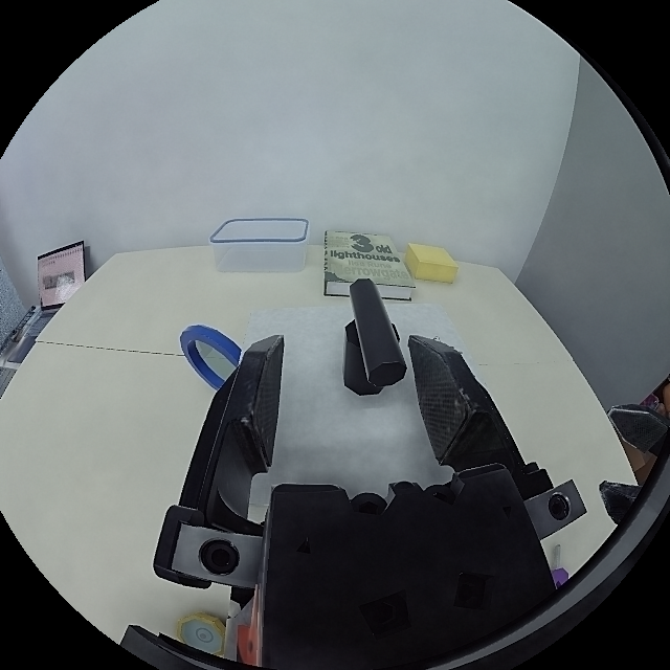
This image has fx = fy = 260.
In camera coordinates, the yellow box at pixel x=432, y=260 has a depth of 523 mm.
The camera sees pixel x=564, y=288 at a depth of 563 mm.
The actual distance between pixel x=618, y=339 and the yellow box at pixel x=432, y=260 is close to 610 mm.
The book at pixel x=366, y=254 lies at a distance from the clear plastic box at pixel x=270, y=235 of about 204 mm.
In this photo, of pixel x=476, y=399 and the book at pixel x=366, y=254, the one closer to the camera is pixel x=476, y=399.
